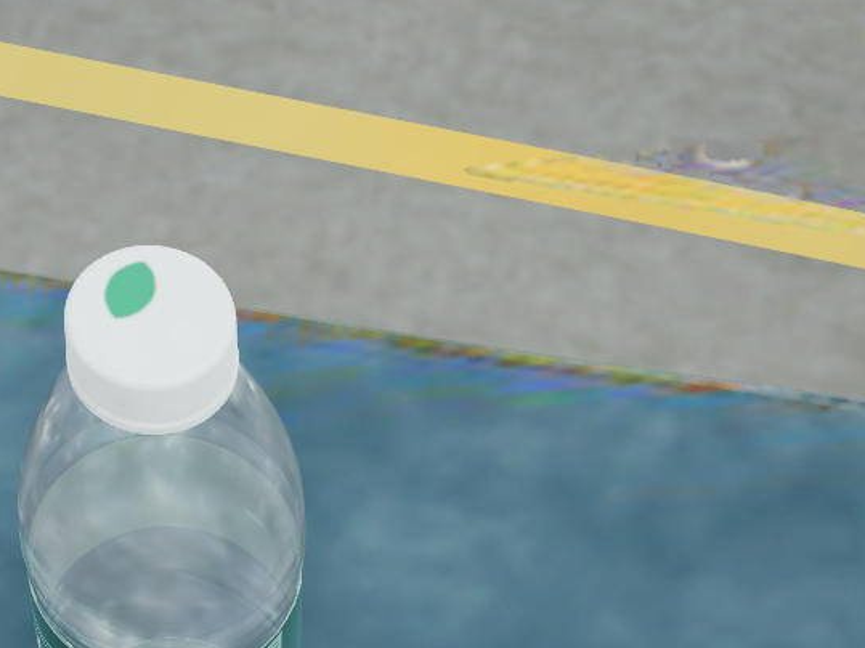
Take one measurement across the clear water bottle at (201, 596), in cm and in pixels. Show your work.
Real size ~ 6.0 cm
Edges: (30, 601), (301, 594)
Apparent size = sqrt((301 - 30)**2 + (601 - 594)**2) = 271 px
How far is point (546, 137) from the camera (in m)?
1.68
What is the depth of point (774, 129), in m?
1.69
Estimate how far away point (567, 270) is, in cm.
161.3
